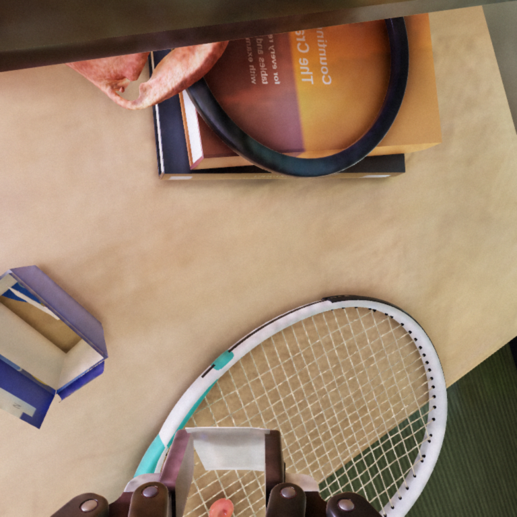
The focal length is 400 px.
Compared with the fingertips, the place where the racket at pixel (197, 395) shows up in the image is higher.
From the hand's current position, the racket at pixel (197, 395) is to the left.
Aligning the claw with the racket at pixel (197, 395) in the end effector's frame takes 4.0 centimeters left and 5.3 centimeters down.
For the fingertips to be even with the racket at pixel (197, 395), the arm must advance 16.1 centimeters.
